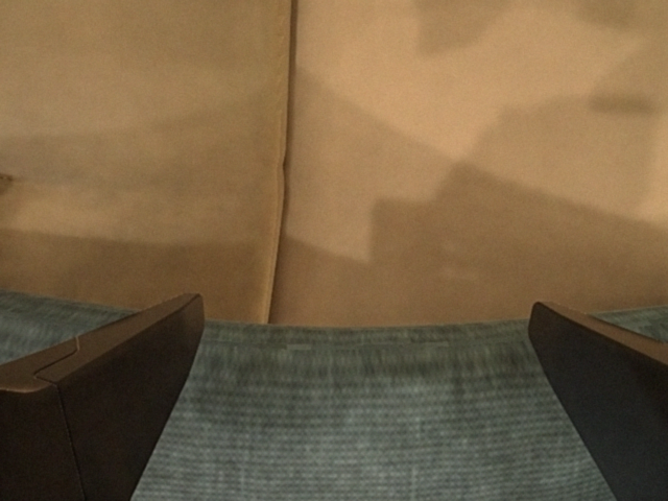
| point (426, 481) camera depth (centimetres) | 14 |
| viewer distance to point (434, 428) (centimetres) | 14 |
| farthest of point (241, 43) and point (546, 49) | point (241, 43) |
